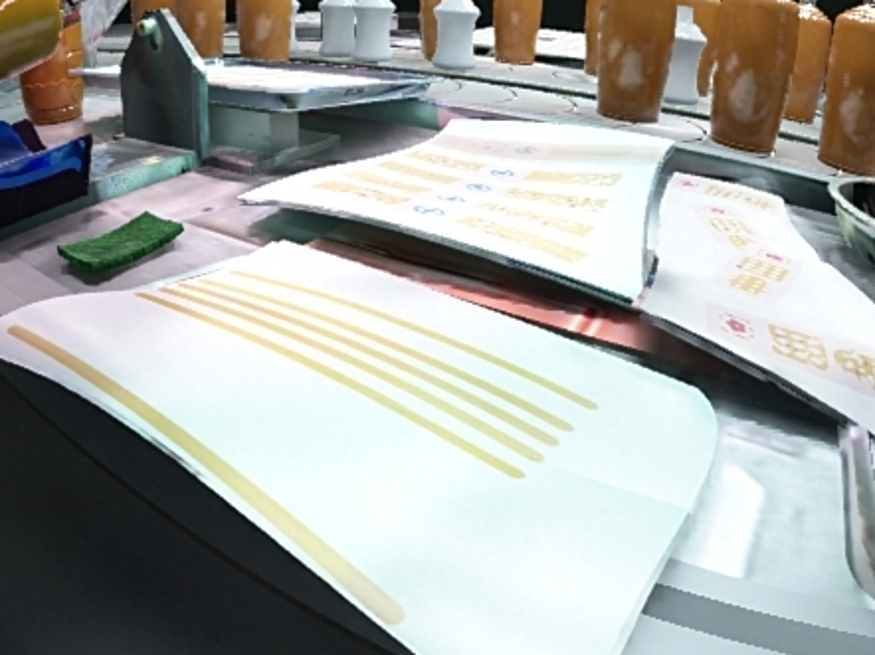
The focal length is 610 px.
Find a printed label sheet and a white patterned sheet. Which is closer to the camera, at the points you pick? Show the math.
Printed label sheet: pixel (553, 198), depth ≈ 40.5 cm
White patterned sheet: pixel (741, 246), depth ≈ 34.7 cm
Depths: 34.7 < 40.5
Closer to the camera: white patterned sheet
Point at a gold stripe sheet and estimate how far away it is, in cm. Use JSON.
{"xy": [438, 489], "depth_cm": 15.8}
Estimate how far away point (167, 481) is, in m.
0.180
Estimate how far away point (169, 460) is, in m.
0.172
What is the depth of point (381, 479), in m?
0.159
